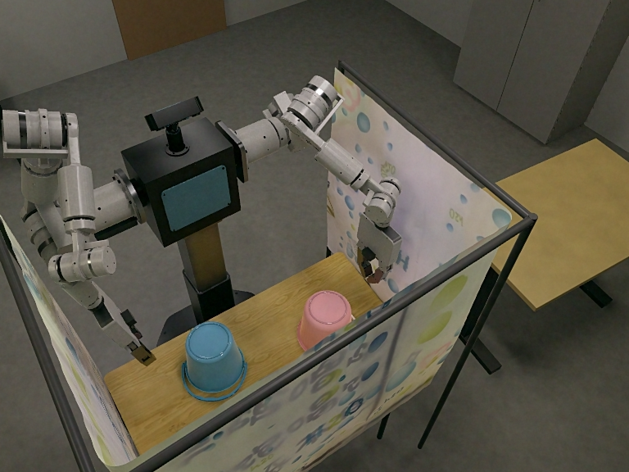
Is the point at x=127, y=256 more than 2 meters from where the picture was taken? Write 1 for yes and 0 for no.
1
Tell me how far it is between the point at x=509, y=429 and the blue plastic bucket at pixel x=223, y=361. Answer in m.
That's roughly 1.50 meters.
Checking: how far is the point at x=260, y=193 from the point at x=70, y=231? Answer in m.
They're about 2.27 meters apart.
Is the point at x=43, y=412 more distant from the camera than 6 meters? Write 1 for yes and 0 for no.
0
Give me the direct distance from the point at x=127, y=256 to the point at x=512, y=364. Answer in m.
approx 2.17 meters
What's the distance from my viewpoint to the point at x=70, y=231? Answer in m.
Roughly 1.21 meters from the viewpoint.
